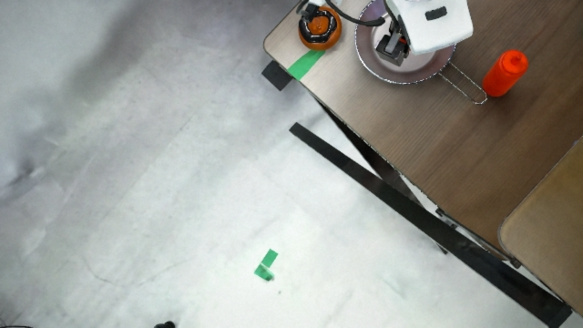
**Using depth, how far is the red squeeze bottle at (x=504, y=74) from the surface at (x=497, y=93)?**
70 millimeters.

**Find the distance between the red squeeze bottle at (x=504, y=74) and the camera.**
734 millimeters.

**From this vantage point, how far off is the surface at (x=497, y=93)?**
800 millimeters.

**Estimate how far from the lens the surface at (x=432, y=28) is.**
614 millimeters.

